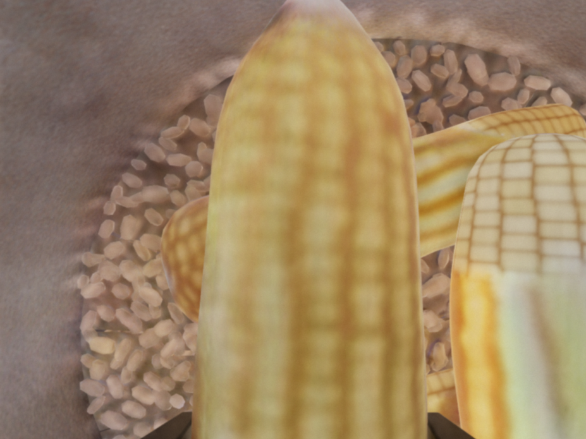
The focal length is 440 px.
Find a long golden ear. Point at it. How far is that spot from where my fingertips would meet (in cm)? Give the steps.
Where the fingertips would meet: at (302, 433), depth ≈ 10.3 cm
Long golden ear: at (267, 355), depth ≈ 7.6 cm
Ahead = object depth - fingertip depth = 7.6 - 10.3 = -2.7 cm
Right of the fingertips ≈ -0.5 cm
Down from the fingertips ≈ -2.7 cm
Distance = sqrt(ahead^2 + right^2 + down^2) = sqrt((-2.7)^2 + (-0.5)^2 + (-2.7)^2) = 3.9 cm
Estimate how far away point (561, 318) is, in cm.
10.7
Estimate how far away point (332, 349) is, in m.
0.075
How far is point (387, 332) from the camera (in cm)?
7.9
